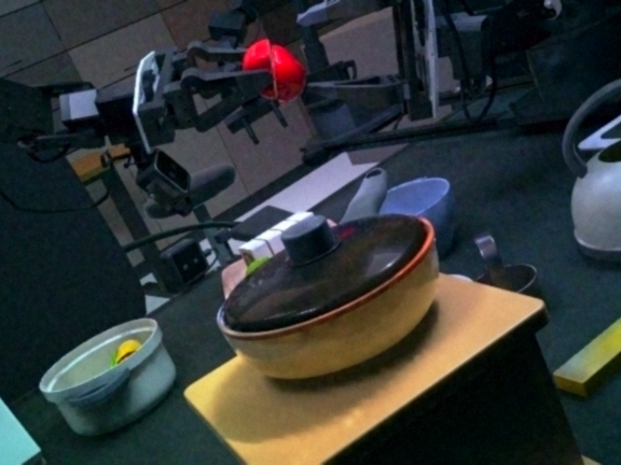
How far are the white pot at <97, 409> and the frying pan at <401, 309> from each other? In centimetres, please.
42.6 centimeters

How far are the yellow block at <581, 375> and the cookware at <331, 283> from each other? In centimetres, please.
19.6 centimeters

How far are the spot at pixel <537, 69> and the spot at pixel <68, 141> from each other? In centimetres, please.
56.3 centimeters

